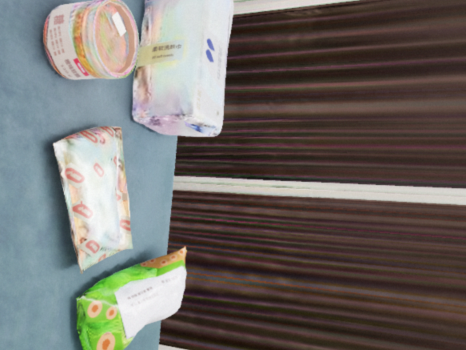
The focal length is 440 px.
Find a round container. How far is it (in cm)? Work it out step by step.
Position in the image: (76, 63)
Edge pixels: (64, 4), (75, 79)
Apparent size = √((75 - 64)² + (79 - 4)²) = 76 px
Actual size ≈ 7.9 cm
Depth = focal length · actual size / apparent size = 440 · 7.9 / 76 = 45.7 cm
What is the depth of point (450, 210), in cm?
102.9
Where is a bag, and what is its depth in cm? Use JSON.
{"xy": [98, 309], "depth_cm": 49.6}
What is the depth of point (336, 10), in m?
0.927
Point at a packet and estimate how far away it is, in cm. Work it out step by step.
Position in the image: (98, 187)
Edge pixels: (85, 129), (110, 255)
Apparent size = √((110 - 85)² + (255 - 129)²) = 128 px
Actual size ≈ 14.9 cm
Depth = focal length · actual size / apparent size = 440 · 14.9 / 128 = 51.2 cm
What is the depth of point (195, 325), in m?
0.961
